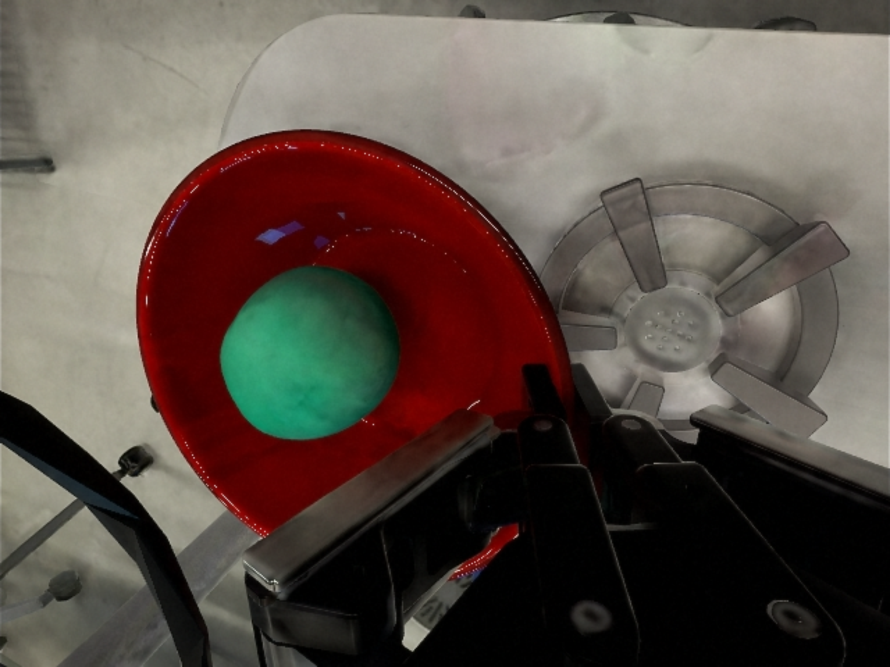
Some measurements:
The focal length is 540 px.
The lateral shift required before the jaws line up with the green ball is 8.1 cm left.
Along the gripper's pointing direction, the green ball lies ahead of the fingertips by 0.6 cm.
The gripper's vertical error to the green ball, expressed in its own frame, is 1.6 cm up.
